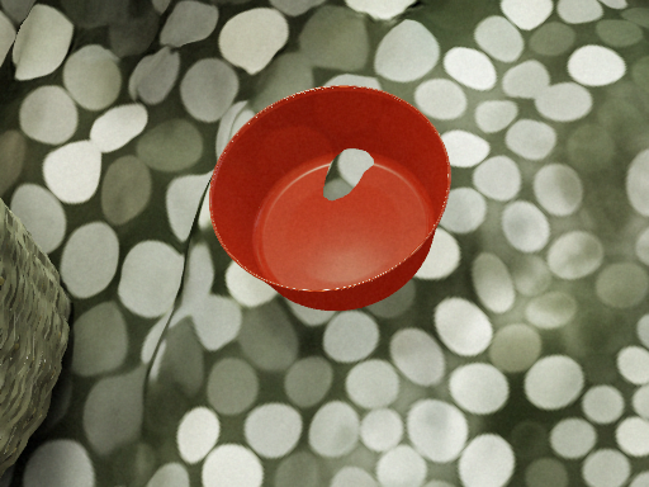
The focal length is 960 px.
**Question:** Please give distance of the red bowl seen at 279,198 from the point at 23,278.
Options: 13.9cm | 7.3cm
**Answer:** 13.9cm

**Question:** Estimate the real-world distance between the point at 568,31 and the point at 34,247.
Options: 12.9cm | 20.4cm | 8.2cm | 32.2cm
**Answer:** 32.2cm

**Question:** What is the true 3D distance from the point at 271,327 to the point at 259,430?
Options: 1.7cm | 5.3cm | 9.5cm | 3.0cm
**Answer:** 5.3cm

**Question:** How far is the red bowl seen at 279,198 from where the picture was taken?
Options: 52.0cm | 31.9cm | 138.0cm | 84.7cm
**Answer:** 52.0cm

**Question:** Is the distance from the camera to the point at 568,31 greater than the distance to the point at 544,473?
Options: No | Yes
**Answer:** Yes

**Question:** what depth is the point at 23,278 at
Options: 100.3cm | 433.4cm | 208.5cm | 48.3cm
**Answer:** 48.3cm

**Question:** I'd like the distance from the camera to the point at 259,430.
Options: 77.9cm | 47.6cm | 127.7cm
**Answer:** 47.6cm

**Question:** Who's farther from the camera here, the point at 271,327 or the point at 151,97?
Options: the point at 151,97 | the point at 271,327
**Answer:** the point at 151,97

